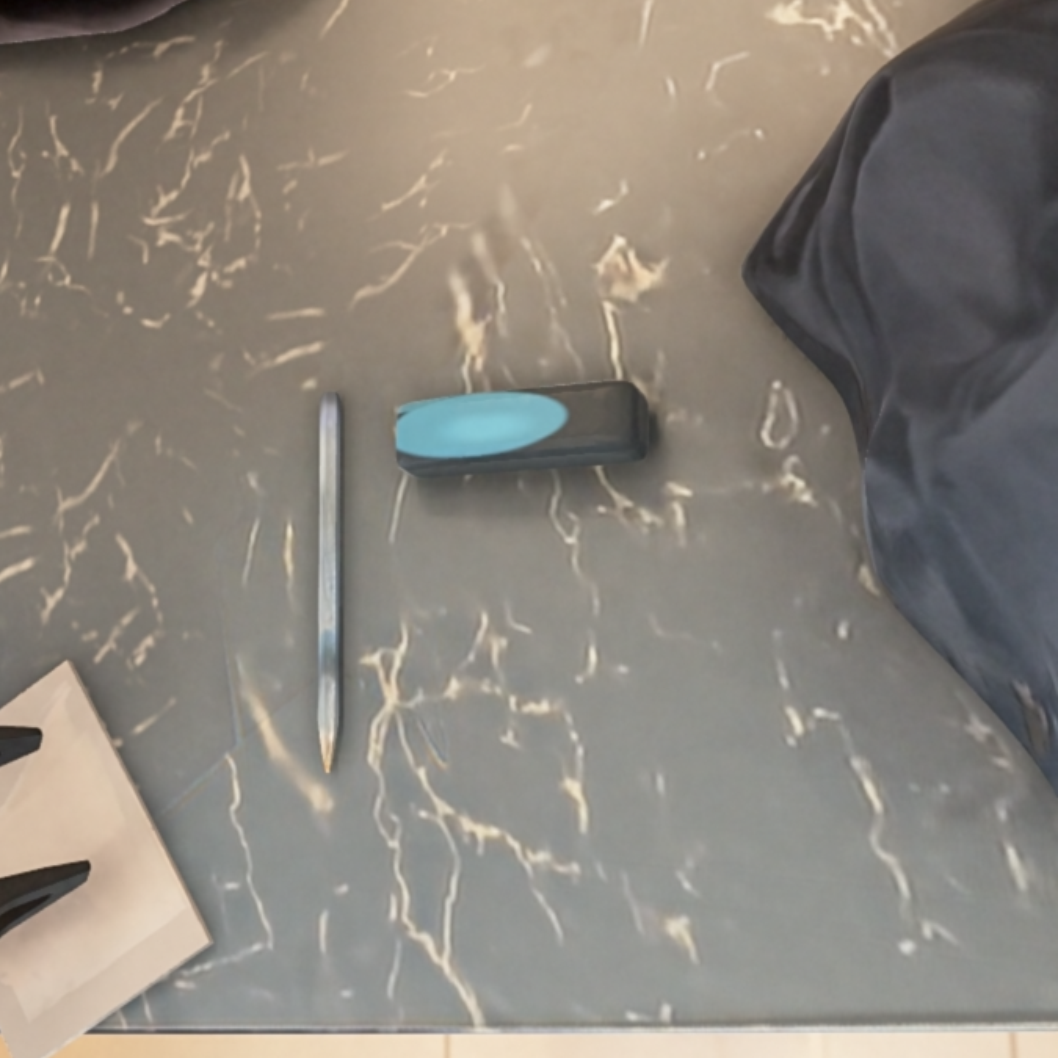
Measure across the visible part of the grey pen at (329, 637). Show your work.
Actual size ≈ 14.3 cm
Opposite edges: (329, 391), (329, 772)
Size in pixels = 772 − 391 = 381 px
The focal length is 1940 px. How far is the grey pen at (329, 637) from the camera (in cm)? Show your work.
Depth = focal length × actual size ÷ size in pixels = 1940 × 14.3 ÷ 381 = 72.8 cm
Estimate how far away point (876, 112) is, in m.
0.608
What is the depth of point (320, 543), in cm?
71.9
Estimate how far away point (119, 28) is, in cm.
80.2
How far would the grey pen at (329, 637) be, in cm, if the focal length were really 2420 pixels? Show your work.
Depth = focal length × actual size ÷ size in pixels = 2420 × 14.3 ÷ 381 = 90.8 cm
